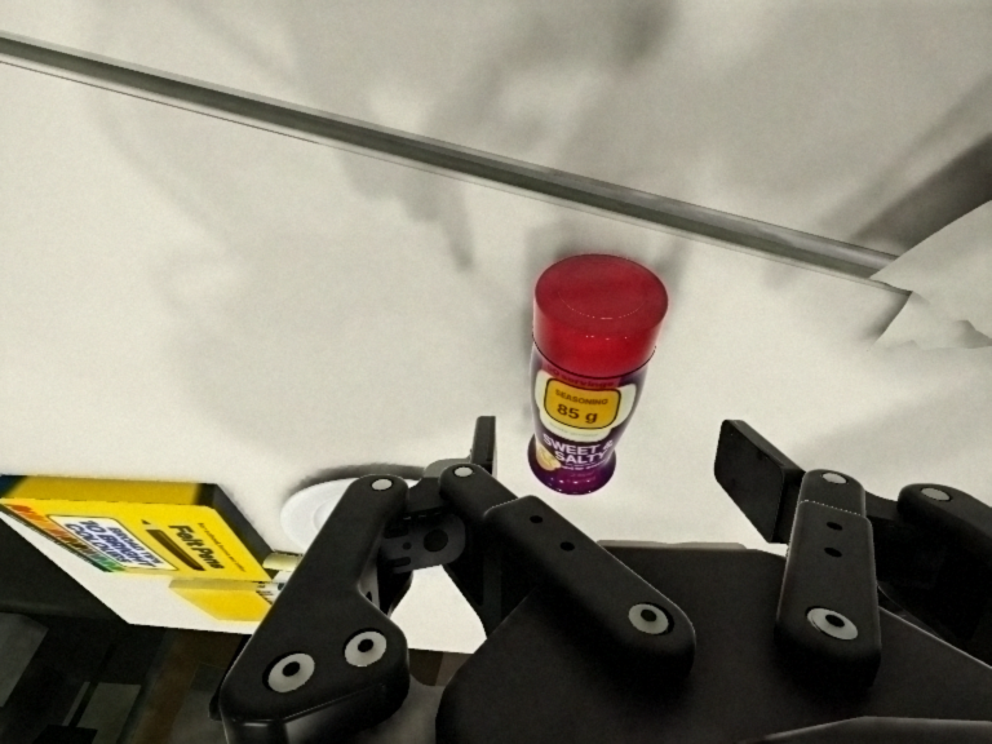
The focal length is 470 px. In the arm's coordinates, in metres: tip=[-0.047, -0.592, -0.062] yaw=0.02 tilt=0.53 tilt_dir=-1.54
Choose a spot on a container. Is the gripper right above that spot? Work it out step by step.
Container: at (601, 404)
Where the gripper would land: (595, 391)
Offset right in the picture: about 0.003 m
Offset up in the picture: about -0.007 m
Picture right, in the arm's axes = (cos(yaw), sin(yaw)) = (cos(0.02), sin(0.02)) = (1.000, 0.020)
Picture up, in the arm's axes = (-sin(yaw), cos(yaw)) = (-0.020, 1.000)
Move = offset right * picture right + offset up * picture up = 0.003 * (1.000, 0.020) + (-0.007) * (-0.020, 1.000) = (0.003, -0.007) m
New position = tip + move = (-0.047, -0.592) + (0.003, -0.007) = (-0.044, -0.599) m
Length of the move = sqrt(0.003^2 + (-0.007)^2) = 0.008 m
Lined up (within 0.02 m)? 0.008 < 0.02, so yes
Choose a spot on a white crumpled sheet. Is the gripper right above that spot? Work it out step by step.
White crumpled sheet: at (938, 310)
Where the gripper would land: (595, 391)
Offset right in the picture: about 0.133 m
Offset up in the picture: about 0.017 m
Picture right, in the arm's axes = (cos(yaw), sin(yaw)) = (cos(0.02), sin(0.02)) = (1.000, 0.020)
Picture up, in the arm's axes = (-sin(yaw), cos(yaw)) = (-0.020, 1.000)
Move = offset right * picture right + offset up * picture up = 0.133 * (1.000, 0.020) + 0.017 * (-0.020, 1.000) = (0.133, 0.020) m
New position = tip + move = (-0.047, -0.592) + (0.133, 0.020) = (0.086, -0.572) m
Length of the move = sqrt(0.133^2 + 0.020^2) = 0.134 m
Lined up (within 0.02 m)? 0.134 >= 0.02, so no
